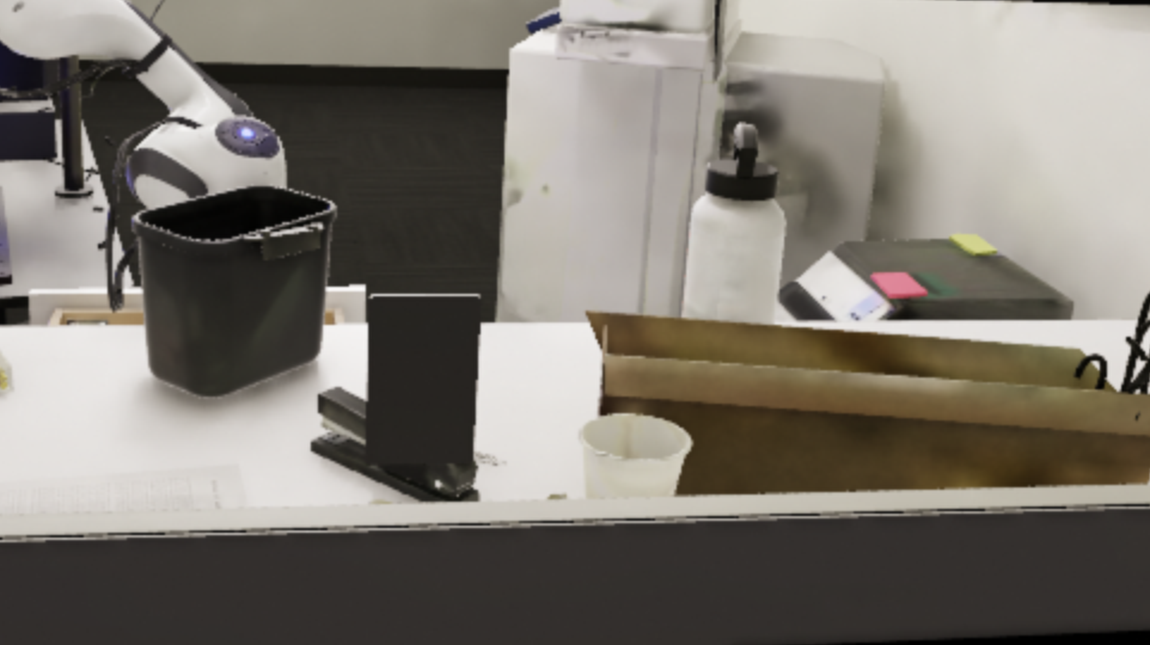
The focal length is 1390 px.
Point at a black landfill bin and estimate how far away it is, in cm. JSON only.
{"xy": [257, 266], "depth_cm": 132.0}
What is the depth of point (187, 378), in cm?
132.7
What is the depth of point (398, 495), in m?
1.17
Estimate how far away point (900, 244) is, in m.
2.68
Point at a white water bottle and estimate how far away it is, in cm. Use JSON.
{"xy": [744, 220], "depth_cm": 130.7}
